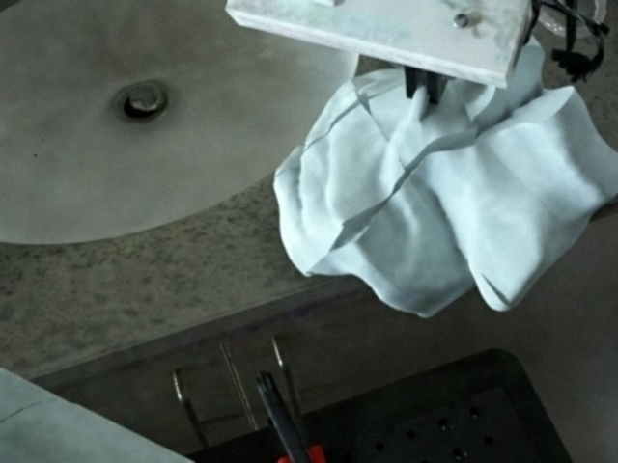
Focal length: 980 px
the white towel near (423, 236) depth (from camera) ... 64.3 cm.
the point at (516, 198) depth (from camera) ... 59.6 cm.
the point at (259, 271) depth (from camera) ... 71.8 cm.
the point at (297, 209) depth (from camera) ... 67.8 cm.
